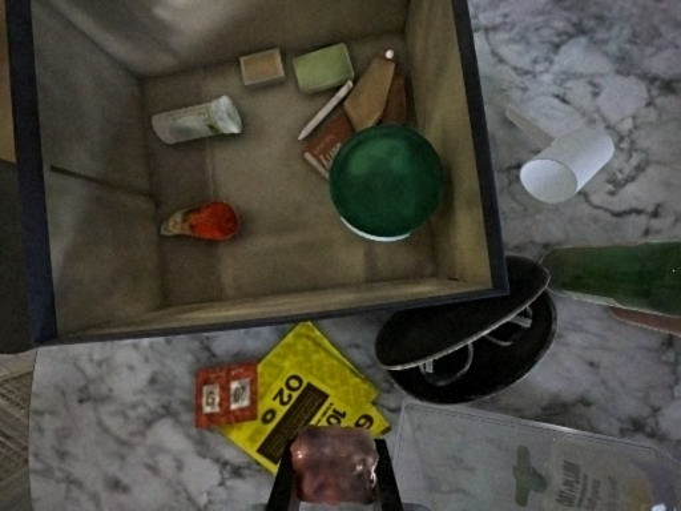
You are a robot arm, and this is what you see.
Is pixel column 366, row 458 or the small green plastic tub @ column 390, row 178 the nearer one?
pixel column 366, row 458

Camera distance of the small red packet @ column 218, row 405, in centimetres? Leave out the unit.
26.2

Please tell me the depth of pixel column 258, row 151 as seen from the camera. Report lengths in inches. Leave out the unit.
10.5

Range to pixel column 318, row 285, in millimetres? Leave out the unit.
261

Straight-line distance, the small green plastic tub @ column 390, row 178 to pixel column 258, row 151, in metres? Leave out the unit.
0.160

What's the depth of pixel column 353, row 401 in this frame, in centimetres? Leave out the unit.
25.6

